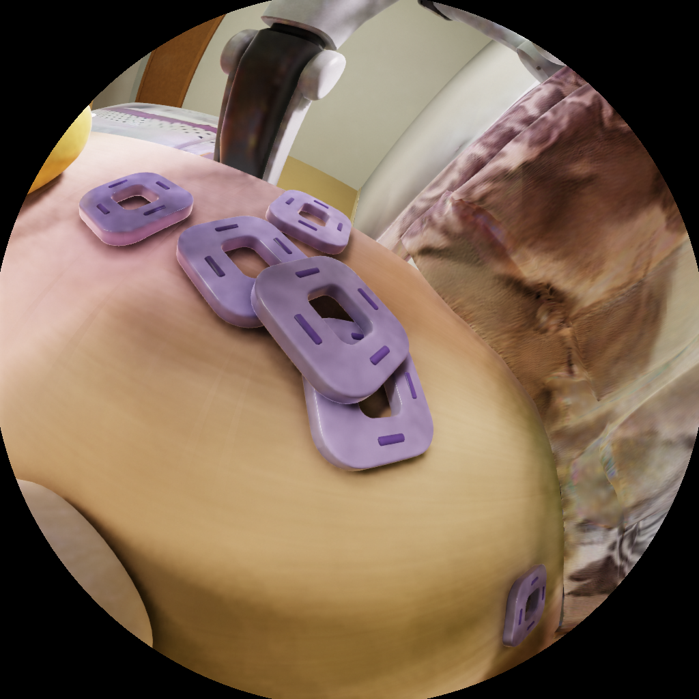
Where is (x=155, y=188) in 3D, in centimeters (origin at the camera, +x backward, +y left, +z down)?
(-6.4, 8.0, -6.6)

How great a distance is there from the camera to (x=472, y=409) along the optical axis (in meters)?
0.108

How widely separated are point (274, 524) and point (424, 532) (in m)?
0.047

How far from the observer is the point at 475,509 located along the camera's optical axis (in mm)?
75

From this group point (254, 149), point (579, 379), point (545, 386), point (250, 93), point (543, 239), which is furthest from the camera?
point (254, 149)

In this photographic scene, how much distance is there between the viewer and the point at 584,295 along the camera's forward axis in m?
0.097

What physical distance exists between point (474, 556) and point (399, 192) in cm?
122.2

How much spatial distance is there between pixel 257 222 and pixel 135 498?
0.098 meters

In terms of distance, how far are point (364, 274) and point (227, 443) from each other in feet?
0.316

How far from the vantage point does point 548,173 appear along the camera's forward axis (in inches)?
2.66

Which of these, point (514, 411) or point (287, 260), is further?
point (514, 411)

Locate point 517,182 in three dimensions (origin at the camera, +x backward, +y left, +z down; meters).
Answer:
(-0.082, -0.084, -0.083)

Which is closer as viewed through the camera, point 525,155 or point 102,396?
point 102,396

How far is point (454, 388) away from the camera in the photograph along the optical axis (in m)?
0.109

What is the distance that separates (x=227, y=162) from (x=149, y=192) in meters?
0.675

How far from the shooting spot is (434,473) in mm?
75

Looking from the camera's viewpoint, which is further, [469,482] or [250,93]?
[250,93]

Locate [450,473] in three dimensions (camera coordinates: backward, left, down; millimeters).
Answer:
(-79, -37, 46)

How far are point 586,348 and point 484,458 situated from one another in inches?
4.27

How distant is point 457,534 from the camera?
0.212ft

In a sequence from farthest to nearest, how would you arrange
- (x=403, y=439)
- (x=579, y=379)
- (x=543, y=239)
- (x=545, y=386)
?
1. (x=545, y=386)
2. (x=579, y=379)
3. (x=543, y=239)
4. (x=403, y=439)

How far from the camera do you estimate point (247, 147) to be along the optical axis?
433mm

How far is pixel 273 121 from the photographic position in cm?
38.2
